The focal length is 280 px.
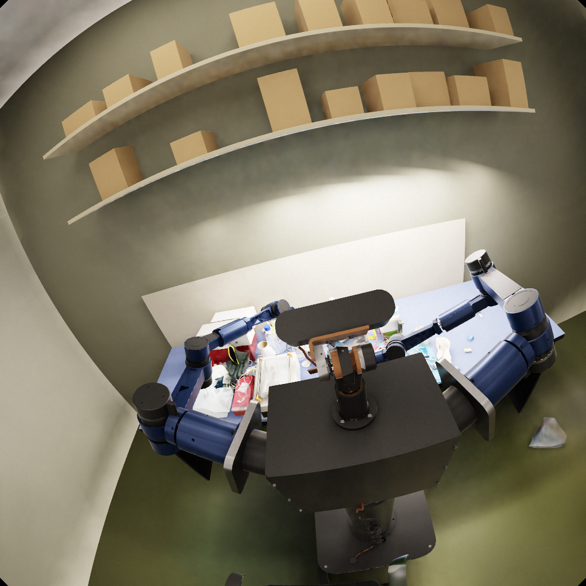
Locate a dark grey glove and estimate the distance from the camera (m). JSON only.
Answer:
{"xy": [241, 364], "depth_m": 1.308}

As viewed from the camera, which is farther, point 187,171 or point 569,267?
point 569,267

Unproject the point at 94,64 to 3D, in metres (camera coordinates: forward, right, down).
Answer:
(0.798, -0.970, -1.115)

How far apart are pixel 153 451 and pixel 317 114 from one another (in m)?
2.50

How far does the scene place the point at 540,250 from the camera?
53.53 inches

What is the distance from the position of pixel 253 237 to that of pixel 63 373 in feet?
5.43

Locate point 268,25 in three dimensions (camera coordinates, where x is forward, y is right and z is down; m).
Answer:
(0.700, -0.091, -0.982)

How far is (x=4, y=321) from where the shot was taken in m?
1.06

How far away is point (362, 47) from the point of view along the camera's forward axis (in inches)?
33.92

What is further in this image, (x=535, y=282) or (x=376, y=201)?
(x=535, y=282)

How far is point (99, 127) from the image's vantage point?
0.86 metres

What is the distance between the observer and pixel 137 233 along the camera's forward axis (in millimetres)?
1291

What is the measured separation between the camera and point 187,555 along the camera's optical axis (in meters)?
1.08

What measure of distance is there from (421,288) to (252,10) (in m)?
1.58

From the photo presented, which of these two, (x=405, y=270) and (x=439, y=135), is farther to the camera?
(x=405, y=270)

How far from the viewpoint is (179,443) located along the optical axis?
0.47 metres

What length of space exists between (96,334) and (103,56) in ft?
5.69

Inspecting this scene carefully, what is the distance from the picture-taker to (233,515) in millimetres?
1311
